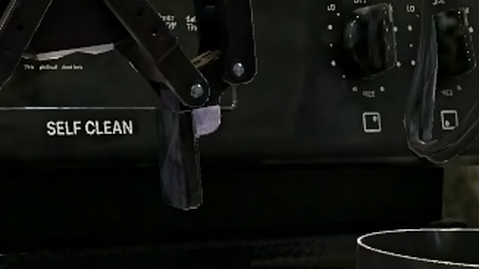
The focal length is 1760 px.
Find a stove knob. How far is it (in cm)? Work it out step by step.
Location: (375, 33)
Edges: (364, 7), (372, 79)
Size in the image = √((372 − 364)² + (79 − 7)²) = 72 px
True size ≈ 5.0 cm
Depth = focal length × true size ÷ size in the image = 1760 × 5.0 ÷ 72 = 122.2 cm
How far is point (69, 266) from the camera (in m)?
1.16
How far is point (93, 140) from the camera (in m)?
1.11
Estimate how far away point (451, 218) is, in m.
1.43
